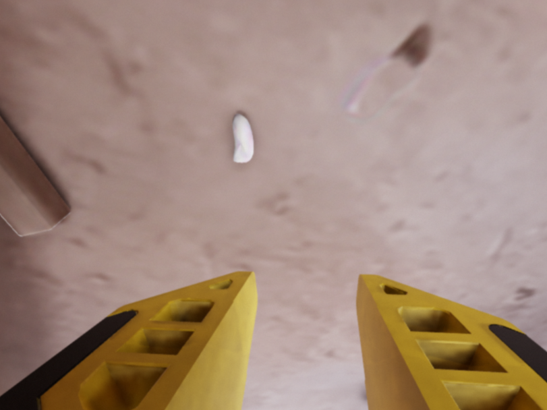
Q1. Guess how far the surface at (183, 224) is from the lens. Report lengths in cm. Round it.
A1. About 20 cm.

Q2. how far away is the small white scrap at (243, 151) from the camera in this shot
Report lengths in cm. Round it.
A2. Around 16 cm.

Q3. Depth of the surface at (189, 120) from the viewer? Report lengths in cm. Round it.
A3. Maybe 16 cm.

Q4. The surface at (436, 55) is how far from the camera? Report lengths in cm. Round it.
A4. Close to 14 cm.

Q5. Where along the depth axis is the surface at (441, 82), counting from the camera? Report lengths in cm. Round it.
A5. Estimated at 14 cm.

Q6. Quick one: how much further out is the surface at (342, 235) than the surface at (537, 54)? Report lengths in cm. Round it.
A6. Close to 6 cm.

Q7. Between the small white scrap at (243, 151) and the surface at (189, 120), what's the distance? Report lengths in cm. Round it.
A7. Looks like 3 cm.

